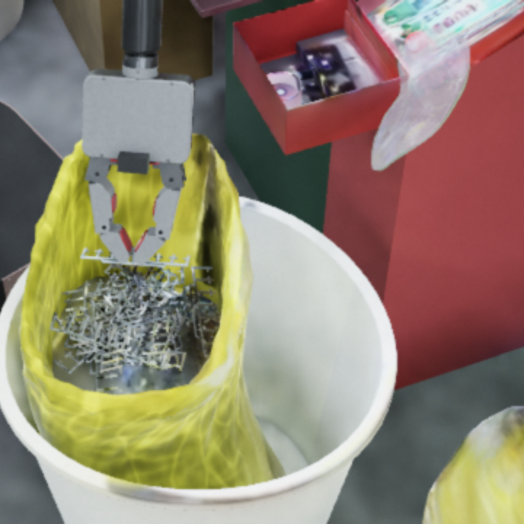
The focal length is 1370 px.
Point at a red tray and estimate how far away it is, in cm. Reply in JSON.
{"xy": [335, 115], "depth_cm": 190.7}
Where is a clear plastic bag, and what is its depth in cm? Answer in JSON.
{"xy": [435, 79], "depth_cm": 185.9}
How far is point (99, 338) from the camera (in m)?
2.016
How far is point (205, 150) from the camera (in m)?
2.042
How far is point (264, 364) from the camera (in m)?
2.344
